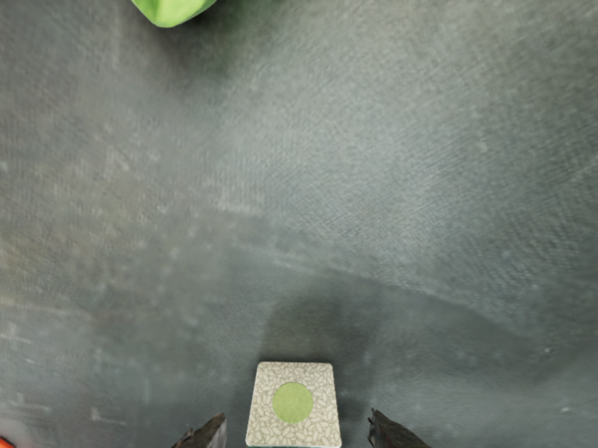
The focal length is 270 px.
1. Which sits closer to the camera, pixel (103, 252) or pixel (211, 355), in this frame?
Pixel (103, 252).
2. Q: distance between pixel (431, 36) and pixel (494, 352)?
139 millimeters.
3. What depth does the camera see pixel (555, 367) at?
134 millimeters.
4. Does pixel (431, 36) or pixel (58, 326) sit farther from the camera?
Pixel (58, 326).
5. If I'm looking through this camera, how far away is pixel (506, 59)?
81 millimeters.
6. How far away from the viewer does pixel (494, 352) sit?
131 millimeters.
